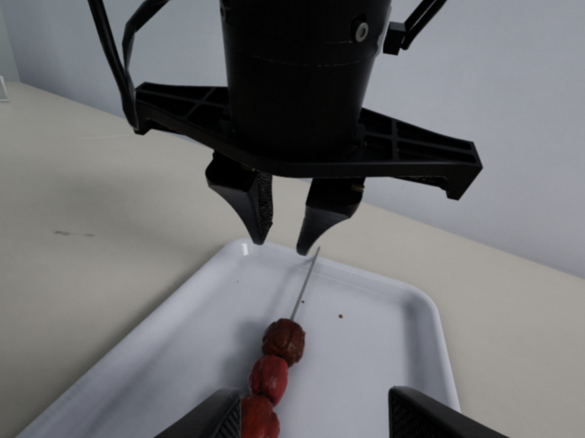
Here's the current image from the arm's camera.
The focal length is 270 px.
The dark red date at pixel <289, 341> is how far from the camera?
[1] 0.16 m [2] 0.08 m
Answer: 1
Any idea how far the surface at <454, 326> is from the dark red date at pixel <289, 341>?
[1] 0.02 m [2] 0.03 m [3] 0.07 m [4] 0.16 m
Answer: 4
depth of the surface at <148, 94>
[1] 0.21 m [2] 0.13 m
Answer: 2
